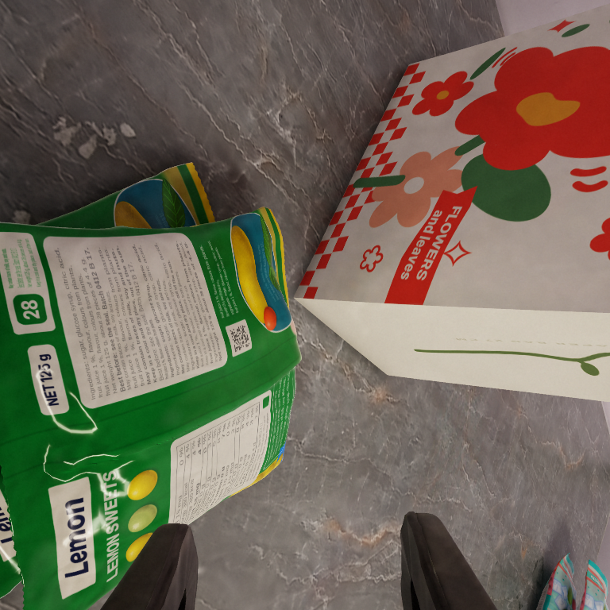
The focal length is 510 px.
**Need the left-right offset of pixel [559, 262] wrt the fingertips.
[a] 108 millimetres left
[b] 108 millimetres right**
b

**what correction lines the end effector up with pixel [268, 110]? horizontal and vertical
[a] 16 millimetres left / 45 millimetres down
[b] 16 millimetres left / 45 millimetres up**
b

**Pixel [268, 110]: how far in front of the fingers, along the direction the hand points?
[a] 255 millimetres
[b] 37 millimetres
[c] 134 millimetres
[d] 71 millimetres**
a

